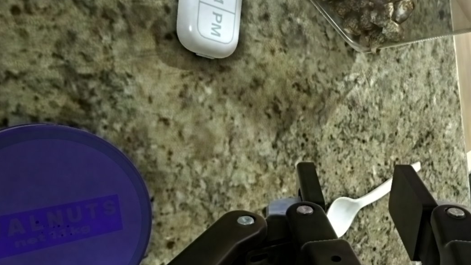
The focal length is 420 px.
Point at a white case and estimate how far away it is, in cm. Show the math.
Pixel: (214, 28)
Endpoints: (178, 7), (240, 12)
Size in pixels = sqrt((240 - 178)^2 + (12 - 7)^2) = 62 px
Real size ≈ 4.4 cm
Distance from the camera = focal length * real size / size in pixels = 420 * 4.4 / 62 = 29.8 cm
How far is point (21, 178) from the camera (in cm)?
22.1
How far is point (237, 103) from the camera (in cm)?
32.4
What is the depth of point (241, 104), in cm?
32.6
